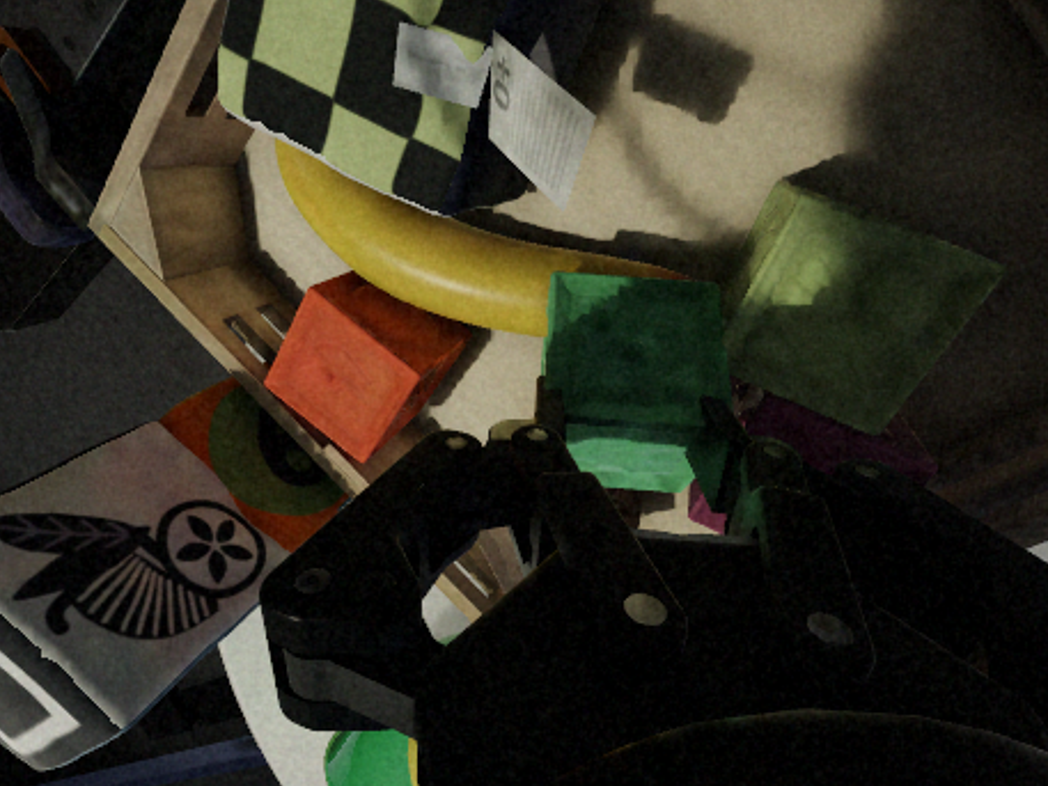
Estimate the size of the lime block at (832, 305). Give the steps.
True size ≈ 7.2 cm
Edge pixels: (734, 263), (943, 352)
Apparent size = √((943 - 734)² + (352 - 263)²) = 227 px
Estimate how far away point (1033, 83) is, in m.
0.160
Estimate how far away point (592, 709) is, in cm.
7.0
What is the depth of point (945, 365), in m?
0.196
